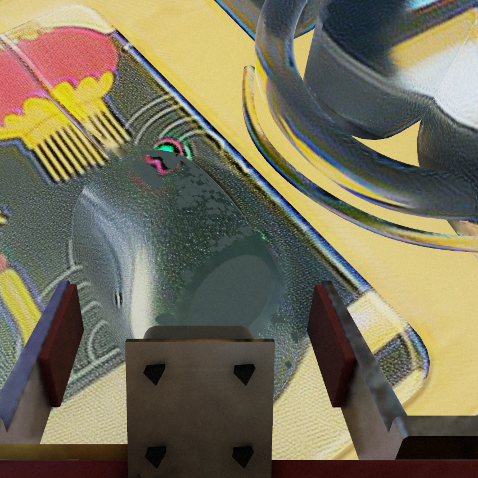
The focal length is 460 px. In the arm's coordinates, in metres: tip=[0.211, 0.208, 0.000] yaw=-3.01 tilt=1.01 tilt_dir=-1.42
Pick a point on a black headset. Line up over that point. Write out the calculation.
Black headset: at (429, 63)
Where the gripper would land: (196, 318)
Offset right in the picture ≈ 0.112 m
Offset up in the picture ≈ 0.117 m
Picture right, in the arm's axes = (cos(yaw), sin(yaw)) = (cos(-3.01), sin(-3.01)) = (-0.991, -0.131)
Picture up, in the arm's axes = (-sin(yaw), cos(yaw)) = (0.131, -0.991)
Move = offset right × picture right + offset up × picture up = 0.112 × (-0.991, -0.131) + 0.117 × (0.131, -0.991) = (-0.096, -0.131) m
New position = tip + move = (0.211, 0.208) + (-0.096, -0.131) = (0.115, 0.077) m
Distance to move = √((-0.096)² + (-0.131)²) = 0.162 m
Already lined up (within 0.02 m)? 0.162 ≥ 0.02, so no
